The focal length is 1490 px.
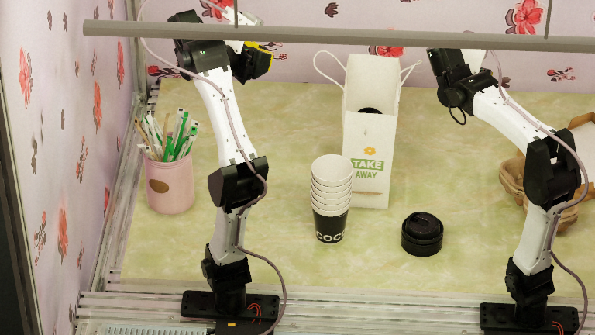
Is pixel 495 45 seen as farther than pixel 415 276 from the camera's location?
No

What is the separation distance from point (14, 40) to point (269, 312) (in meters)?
0.852

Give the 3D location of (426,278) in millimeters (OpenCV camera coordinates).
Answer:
(272, 235, 3139)

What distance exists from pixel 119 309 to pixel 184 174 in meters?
0.342

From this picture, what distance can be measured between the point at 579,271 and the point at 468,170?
38.9 cm

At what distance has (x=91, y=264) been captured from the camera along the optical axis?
127.46 inches

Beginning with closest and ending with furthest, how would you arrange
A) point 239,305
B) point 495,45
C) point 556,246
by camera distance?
point 495,45, point 239,305, point 556,246

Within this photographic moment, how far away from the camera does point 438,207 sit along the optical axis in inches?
130.34

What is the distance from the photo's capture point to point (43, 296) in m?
2.784

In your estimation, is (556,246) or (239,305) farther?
(556,246)

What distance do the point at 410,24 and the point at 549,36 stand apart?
1.232 meters

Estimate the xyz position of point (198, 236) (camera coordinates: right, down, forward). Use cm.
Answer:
(-21.5, 15.1, 323.8)

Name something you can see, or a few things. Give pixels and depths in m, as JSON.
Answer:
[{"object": "pink cup", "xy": [172, 180], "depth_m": 3.225}, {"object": "white paper takeout bag", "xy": [380, 75], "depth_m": 3.327}, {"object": "stacked paper cup", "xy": [333, 167], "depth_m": 3.161}]

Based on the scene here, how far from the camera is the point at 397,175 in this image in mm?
3393

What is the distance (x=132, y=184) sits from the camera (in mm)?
3445

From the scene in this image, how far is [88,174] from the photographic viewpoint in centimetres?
317.1

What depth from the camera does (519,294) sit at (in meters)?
2.943

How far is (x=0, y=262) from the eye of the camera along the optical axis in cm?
429.7
